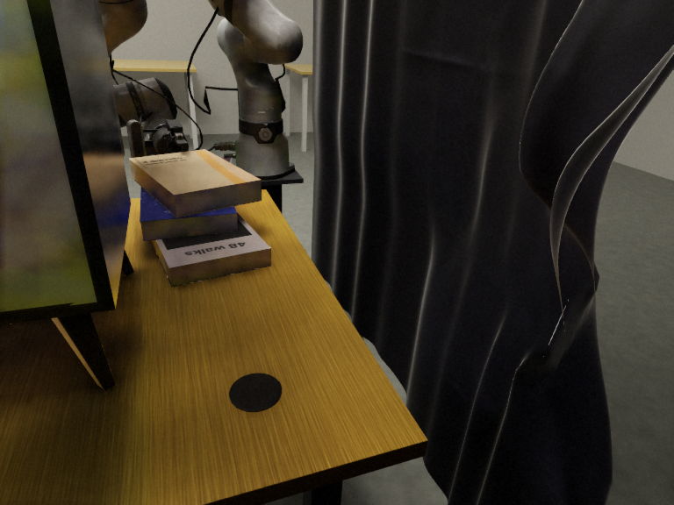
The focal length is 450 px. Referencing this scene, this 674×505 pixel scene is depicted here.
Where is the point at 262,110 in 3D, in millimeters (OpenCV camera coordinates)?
(-190, -363, 1143)

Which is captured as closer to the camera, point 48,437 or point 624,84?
point 48,437

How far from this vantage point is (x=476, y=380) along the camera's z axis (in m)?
1.02

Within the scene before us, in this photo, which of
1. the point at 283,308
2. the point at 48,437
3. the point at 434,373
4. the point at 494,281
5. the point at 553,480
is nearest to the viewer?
the point at 48,437

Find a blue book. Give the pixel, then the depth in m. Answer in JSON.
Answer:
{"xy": [190, 225], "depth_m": 0.799}

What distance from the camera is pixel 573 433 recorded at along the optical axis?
727 millimetres

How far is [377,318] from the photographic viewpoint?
1704mm

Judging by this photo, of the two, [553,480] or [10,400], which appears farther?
[553,480]

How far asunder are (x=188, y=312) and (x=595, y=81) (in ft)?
2.01

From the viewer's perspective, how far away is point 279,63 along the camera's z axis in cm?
108.4

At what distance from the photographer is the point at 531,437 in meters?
0.80

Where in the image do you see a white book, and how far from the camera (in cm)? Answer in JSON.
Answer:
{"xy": [226, 248], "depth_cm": 77.2}

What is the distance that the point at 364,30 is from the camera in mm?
1394

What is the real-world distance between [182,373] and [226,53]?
34.82 inches

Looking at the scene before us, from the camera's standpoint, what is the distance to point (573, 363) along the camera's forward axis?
2.227ft

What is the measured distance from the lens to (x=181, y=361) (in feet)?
1.86

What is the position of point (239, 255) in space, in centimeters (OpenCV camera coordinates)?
(-16.6, 0.5, 75.7)

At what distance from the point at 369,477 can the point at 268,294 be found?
2.656ft

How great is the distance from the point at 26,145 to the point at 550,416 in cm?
81.6
